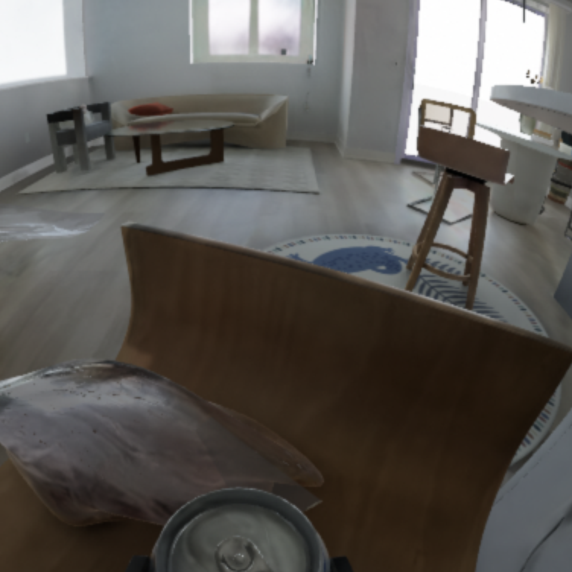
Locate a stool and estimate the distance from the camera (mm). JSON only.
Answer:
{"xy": [481, 160], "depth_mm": 1097}

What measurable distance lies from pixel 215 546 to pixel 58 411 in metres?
0.103

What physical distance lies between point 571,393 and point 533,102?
1.121m

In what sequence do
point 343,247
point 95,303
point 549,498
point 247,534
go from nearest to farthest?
point 247,534 → point 549,498 → point 95,303 → point 343,247

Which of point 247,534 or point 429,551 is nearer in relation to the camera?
point 247,534

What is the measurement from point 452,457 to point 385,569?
93 mm

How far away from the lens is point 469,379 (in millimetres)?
213

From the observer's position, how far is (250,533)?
0.333ft

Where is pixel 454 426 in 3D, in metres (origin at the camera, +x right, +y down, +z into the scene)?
(0.122, 0.096, 0.227)

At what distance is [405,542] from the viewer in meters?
0.196

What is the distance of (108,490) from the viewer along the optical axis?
0.152 m

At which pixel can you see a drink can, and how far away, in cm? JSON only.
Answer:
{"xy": [230, 571], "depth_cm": 8.7}

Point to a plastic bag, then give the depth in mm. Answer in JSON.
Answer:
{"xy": [139, 466], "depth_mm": 153}

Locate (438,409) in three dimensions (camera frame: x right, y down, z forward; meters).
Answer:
(0.109, 0.084, 0.230)

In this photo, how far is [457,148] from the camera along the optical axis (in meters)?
1.137

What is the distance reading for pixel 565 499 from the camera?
402mm

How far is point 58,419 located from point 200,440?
7.3 cm

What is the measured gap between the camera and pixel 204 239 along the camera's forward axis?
10.02 inches

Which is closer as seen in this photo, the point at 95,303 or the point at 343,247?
the point at 95,303

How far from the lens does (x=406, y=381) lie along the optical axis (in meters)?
0.235
